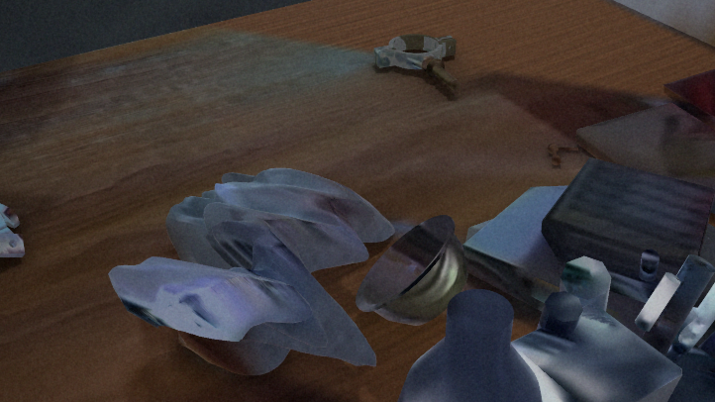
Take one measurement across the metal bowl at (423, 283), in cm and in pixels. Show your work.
True size ≈ 7.5 cm
Edge pixels: (380, 315), (457, 238)
Apparent size = √((457 − 380)² + (315 − 238)²) = 109 px
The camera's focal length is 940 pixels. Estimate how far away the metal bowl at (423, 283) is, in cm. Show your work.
Depth = focal length × true size ÷ apparent size = 940 × 7.5 ÷ 109 = 64.7 cm
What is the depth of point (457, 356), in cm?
39.3
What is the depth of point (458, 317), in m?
0.390
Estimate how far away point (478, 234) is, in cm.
74.0
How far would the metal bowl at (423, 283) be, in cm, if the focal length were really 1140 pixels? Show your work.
Depth = focal length × true size ÷ apparent size = 1140 × 7.5 ÷ 109 = 78.4 cm
